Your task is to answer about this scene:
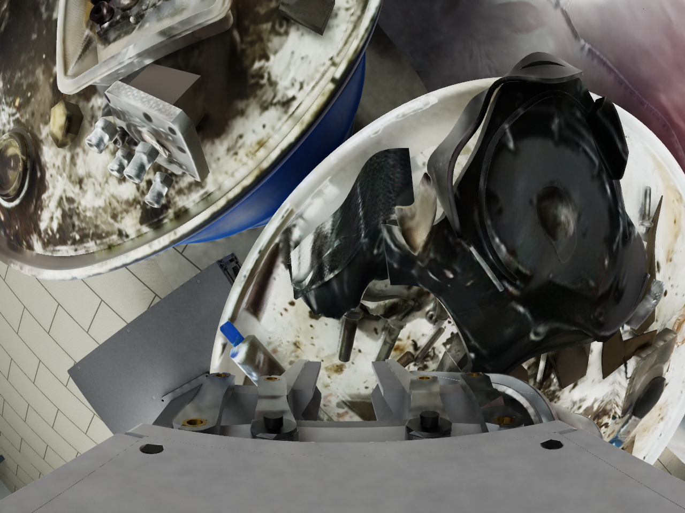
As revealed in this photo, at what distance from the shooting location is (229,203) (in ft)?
0.78

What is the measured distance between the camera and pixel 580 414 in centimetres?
24.3

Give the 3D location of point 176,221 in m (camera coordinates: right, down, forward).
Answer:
(-0.131, -0.028, 0.254)

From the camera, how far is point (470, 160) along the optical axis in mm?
183

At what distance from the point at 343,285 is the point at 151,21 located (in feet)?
0.89

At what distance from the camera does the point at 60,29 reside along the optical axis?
0.18 metres

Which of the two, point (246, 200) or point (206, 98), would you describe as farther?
point (246, 200)

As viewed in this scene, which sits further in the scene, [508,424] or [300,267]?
[300,267]

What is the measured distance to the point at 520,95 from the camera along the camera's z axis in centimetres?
17.3

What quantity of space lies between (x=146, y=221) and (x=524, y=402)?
0.948 feet

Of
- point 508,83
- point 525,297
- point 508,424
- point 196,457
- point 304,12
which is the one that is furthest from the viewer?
point 304,12

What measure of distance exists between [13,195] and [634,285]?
54.1cm

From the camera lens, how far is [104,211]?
249 mm

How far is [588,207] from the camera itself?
0.600 feet

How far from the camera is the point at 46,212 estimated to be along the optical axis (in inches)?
9.73

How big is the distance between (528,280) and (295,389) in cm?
15.2

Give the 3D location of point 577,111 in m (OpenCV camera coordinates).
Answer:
(0.146, -0.090, 0.171)
